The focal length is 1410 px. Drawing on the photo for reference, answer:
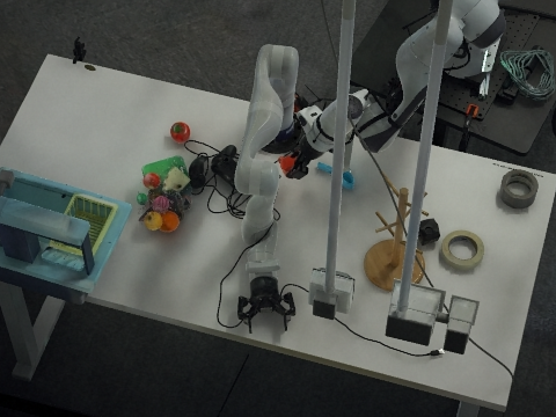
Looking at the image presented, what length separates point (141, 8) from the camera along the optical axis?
17.528 feet

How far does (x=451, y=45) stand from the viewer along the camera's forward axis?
3.526 metres

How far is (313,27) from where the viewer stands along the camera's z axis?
5295mm

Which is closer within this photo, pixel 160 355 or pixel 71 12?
pixel 160 355

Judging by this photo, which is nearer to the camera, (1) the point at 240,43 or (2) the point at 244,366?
(2) the point at 244,366

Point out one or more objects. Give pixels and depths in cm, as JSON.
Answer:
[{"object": "toy dish rack", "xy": [111, 216], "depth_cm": 378.4}, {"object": "beige tape roll", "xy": [450, 239], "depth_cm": 384.6}, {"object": "black faceted block", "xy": [426, 229], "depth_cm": 383.4}]

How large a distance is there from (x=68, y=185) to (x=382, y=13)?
3.761 feet

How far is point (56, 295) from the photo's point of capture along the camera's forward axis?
375.1cm

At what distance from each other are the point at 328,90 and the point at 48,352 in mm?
1418

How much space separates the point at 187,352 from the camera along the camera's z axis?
14.774 feet

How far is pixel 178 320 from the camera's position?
372.5 centimetres

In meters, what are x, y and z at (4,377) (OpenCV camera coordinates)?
(-0.864, 0.531, 4.450)

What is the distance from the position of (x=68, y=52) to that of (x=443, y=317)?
2.353m

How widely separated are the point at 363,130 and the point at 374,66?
53.9 centimetres

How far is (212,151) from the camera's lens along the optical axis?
404.2 centimetres

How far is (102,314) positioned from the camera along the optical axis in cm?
458.1

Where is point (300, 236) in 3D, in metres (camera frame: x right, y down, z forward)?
(0.062, 0.078, 3.877)

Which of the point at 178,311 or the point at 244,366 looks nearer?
the point at 178,311
